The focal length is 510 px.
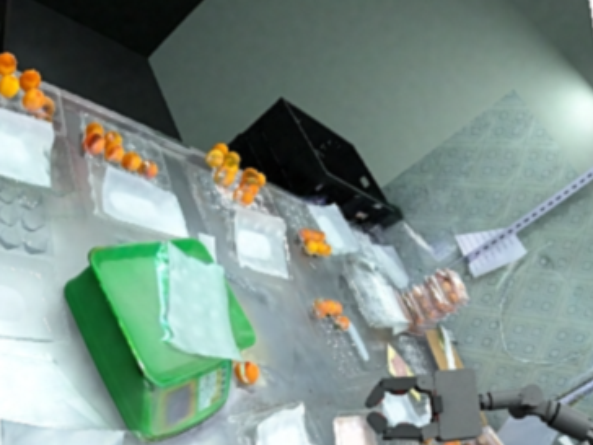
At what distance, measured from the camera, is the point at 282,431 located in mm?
960

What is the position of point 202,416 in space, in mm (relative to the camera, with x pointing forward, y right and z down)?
(788, -150, 317)

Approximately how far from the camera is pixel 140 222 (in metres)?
1.00

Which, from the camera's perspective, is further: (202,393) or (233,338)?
(233,338)

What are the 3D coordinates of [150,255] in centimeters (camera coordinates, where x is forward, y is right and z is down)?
(80.9, -23.6, 5.2)

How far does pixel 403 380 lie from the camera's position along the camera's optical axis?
1.20m

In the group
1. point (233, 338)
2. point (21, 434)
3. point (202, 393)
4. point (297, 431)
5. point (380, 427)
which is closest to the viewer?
point (21, 434)

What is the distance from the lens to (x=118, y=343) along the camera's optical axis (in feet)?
2.26

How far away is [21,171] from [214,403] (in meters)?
0.51

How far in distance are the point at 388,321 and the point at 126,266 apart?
1041 millimetres

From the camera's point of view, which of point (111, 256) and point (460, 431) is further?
point (460, 431)

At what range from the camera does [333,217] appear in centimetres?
180.3

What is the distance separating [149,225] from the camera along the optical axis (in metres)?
1.01

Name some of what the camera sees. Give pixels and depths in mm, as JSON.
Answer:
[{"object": "pale rectangular sheet", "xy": [193, 295], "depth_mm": 824}]

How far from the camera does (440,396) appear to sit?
3.780 feet

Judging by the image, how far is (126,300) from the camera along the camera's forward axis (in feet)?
2.30

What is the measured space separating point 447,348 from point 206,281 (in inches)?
51.24

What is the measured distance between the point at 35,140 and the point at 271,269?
674 millimetres
